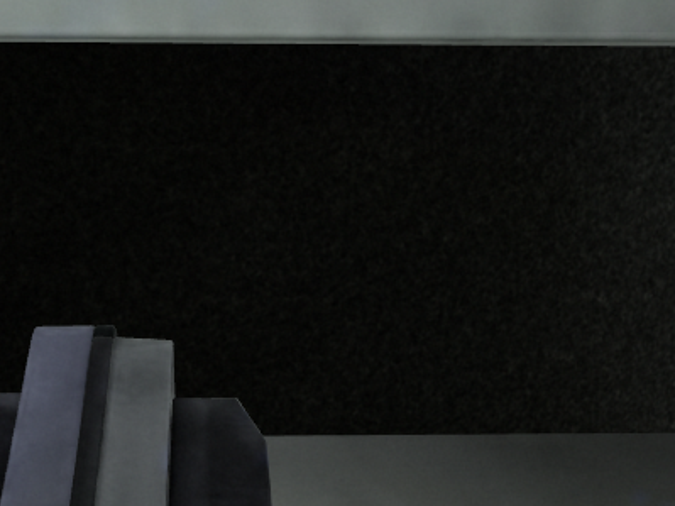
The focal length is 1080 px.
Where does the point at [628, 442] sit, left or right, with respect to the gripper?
right
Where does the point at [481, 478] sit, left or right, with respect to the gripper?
right
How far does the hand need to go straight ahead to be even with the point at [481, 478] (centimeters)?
10 cm
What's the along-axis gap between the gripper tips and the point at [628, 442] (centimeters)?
13 cm
